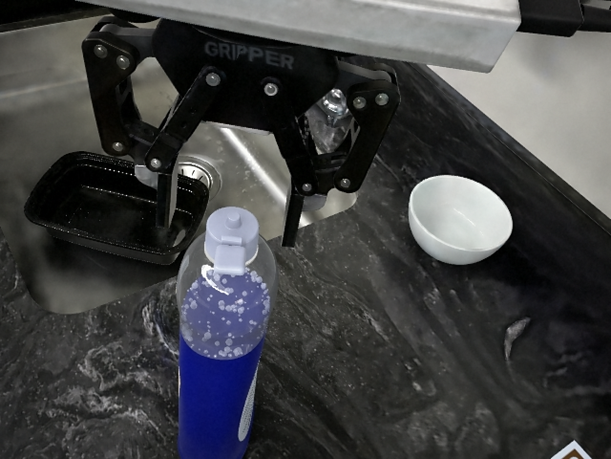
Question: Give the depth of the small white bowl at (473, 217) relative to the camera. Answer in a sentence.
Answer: The distance between the camera and the small white bowl at (473, 217) comes out to 73.8 cm.

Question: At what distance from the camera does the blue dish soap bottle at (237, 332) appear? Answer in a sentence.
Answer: The blue dish soap bottle at (237, 332) sits 35.6 cm from the camera.

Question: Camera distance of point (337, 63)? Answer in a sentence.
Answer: The depth of point (337, 63) is 27.0 cm.

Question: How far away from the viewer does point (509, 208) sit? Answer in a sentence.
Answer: The distance from the camera to point (509, 208) is 72.7 cm.

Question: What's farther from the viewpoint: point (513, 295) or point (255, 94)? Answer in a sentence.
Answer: Of point (513, 295) and point (255, 94), the more remote from the camera is point (513, 295).

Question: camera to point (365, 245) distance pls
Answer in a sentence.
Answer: Point (365, 245) has a depth from the camera of 70.6 cm.

